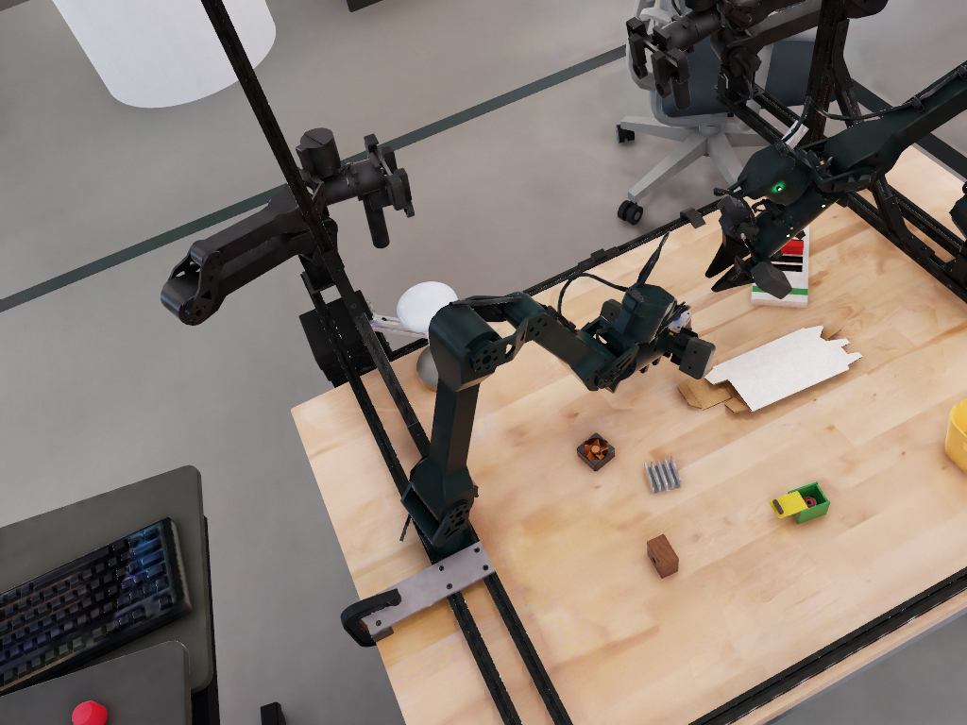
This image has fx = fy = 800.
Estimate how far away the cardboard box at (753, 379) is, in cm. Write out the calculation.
True span ~ 25.7 cm
Endpoints: (692, 406), (847, 339)
Span in pixels = sqrt((847 - 692)**2 + (406 - 339)**2) = 169 px
Depth = focal length * true span / span in pixels = 800 * 25.7 / 169 = 121.7 cm
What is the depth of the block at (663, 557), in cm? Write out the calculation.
True span ~ 5.5 cm
Endpoints: (652, 539), (673, 573)
Span in pixels = sqrt((673 - 652)**2 + (573 - 539)**2) = 40 px
Depth = focal length * true span / span in pixels = 800 * 5.5 / 40 = 110.0 cm
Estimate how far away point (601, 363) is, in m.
1.039
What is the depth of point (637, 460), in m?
1.182
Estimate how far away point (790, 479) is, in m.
1.122
